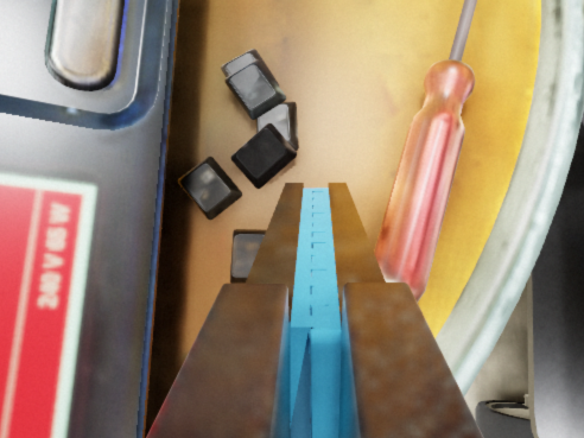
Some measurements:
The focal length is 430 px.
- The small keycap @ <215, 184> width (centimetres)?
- 1.1 cm
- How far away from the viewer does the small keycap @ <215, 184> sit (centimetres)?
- 10.6 cm
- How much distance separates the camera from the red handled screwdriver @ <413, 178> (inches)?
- 3.8 in
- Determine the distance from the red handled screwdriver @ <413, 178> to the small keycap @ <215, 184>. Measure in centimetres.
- 4.8 cm
